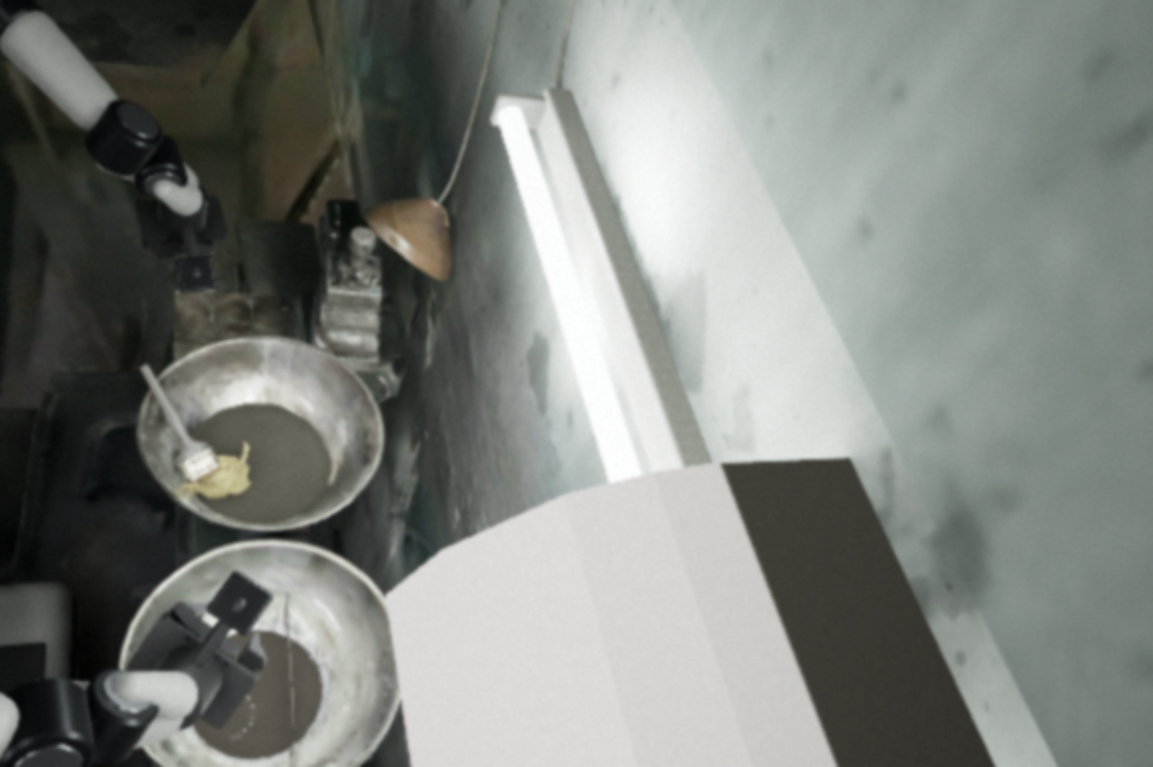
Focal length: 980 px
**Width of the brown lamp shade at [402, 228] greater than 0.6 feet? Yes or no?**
No.

